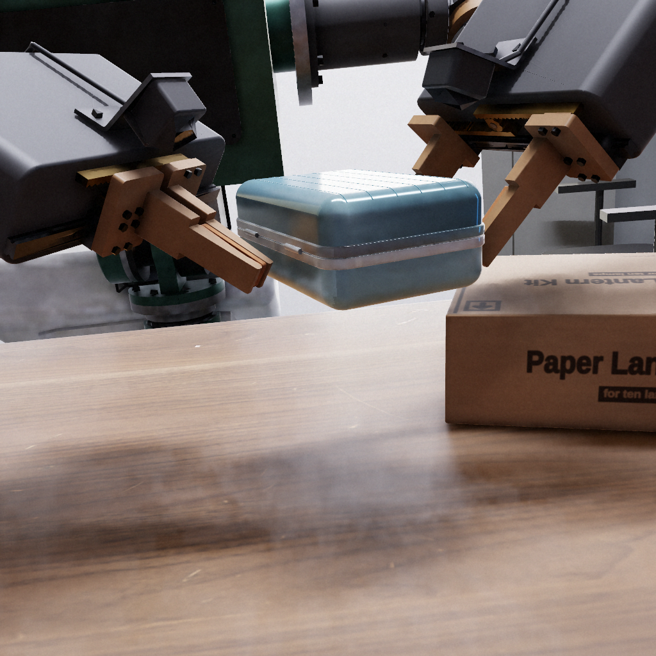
The point at column 221, row 166 vs the point at column 154, row 604, which is nearer the lens? Tell me briefly.
The point at column 154, row 604 is nearer the lens.
How long would a straight line from the point at column 304, row 576 to the blue case near column 330, row 216 be? Tell me briefly.
Just about 14.5 cm.
The point at column 236, row 107 or the blue case near column 330, row 216: which one is nearer the camera? Tell me briefly.
The blue case near column 330, row 216 is nearer the lens.
I want to know how far the point at column 159, row 592 is from the point at column 154, row 604. Tell me briefly.
~0.7 cm
I'm checking: the point at column 304, row 576 further than 50 cm from the camera?
No
Depth to the point at column 134, row 497, please. Tell me briefly.
Its depth is about 35.3 cm.
Estimate depth: the point at column 619, row 25. Tell me briefly.
The point at column 619, row 25 sits about 28.6 cm away.
